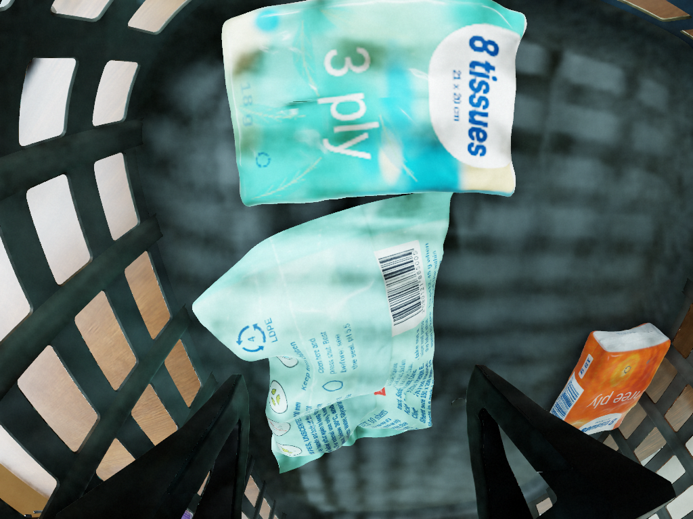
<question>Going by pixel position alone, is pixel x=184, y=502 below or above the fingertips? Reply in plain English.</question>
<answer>Pixel x=184, y=502 appears below the fingertips in the photo.</answer>
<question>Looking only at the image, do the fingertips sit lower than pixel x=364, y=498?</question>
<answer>No.</answer>
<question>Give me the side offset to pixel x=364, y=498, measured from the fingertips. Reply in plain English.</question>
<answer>For pixel x=364, y=498: 1.0 centimetres to the right.</answer>
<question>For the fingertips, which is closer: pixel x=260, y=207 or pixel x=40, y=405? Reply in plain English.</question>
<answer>That would be pixel x=260, y=207.</answer>
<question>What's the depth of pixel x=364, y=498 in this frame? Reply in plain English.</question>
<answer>Pixel x=364, y=498 sits about 22.1 centimetres away.</answer>
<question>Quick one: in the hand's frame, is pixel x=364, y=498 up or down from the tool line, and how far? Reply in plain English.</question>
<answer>Target offset 17.7 centimetres down.</answer>
